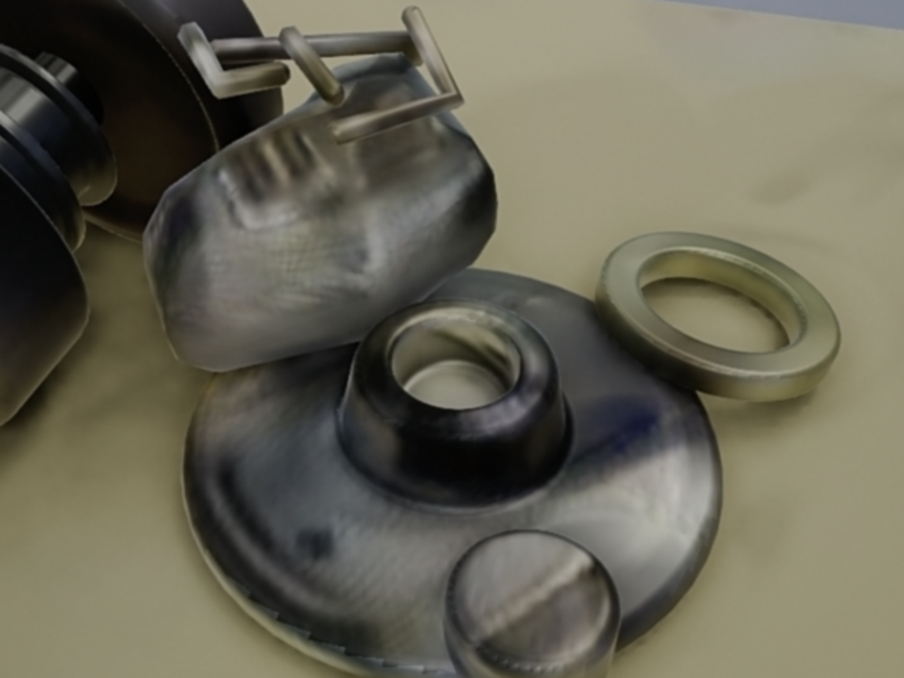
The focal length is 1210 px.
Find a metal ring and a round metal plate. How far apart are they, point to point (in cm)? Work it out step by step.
Metal ring: pixel (688, 357), depth ≈ 16.5 cm
Round metal plate: pixel (515, 533), depth ≈ 14.2 cm
Offset in the image plane ≈ 3.3 cm
Depth offset = 16.5 − 14.2 = 2.3 cm
Total distance = √(offset in the image plane² + depth offset²) = √(3.3² + 2.3²) = 4.0 cm
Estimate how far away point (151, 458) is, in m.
0.167
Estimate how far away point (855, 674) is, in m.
0.143
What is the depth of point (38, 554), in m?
0.155
